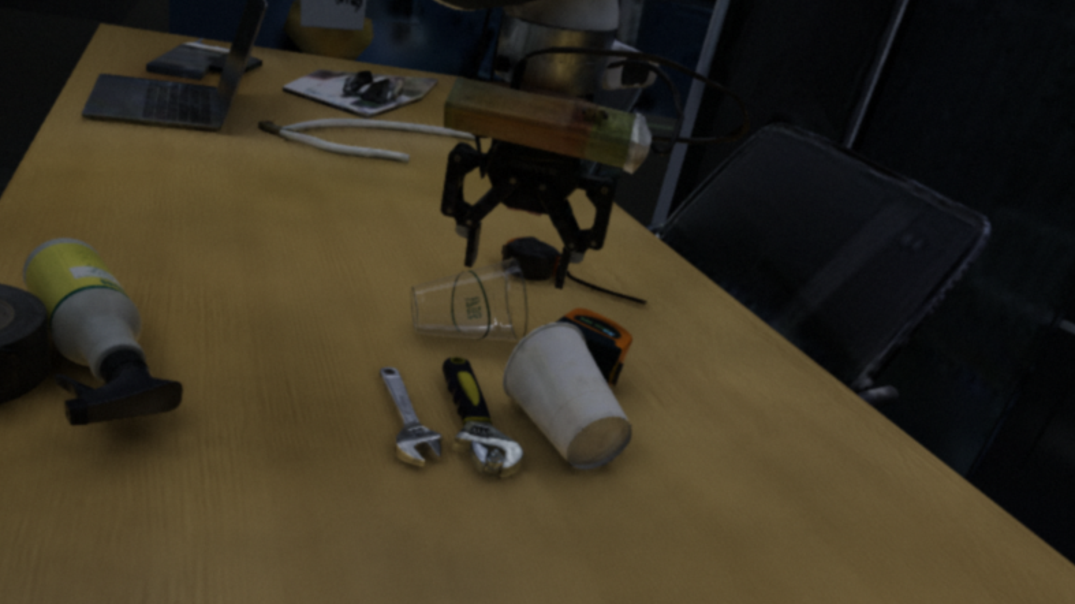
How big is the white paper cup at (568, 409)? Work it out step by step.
True size ≈ 12.9 cm
Endpoints: (528, 333), (599, 467)
Size in the image = √((599 - 528)² + (467 - 333)²) = 152 px
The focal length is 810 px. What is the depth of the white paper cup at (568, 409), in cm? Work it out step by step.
Distance from the camera = focal length × true size / size in the image = 810 × 12.9 / 152 = 68.7 cm
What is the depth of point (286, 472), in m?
0.607
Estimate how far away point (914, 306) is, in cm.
92.7
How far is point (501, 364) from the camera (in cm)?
81.9
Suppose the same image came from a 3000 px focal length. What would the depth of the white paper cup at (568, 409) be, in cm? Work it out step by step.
Distance from the camera = focal length × true size / size in the image = 3000 × 12.9 / 152 = 254.6 cm
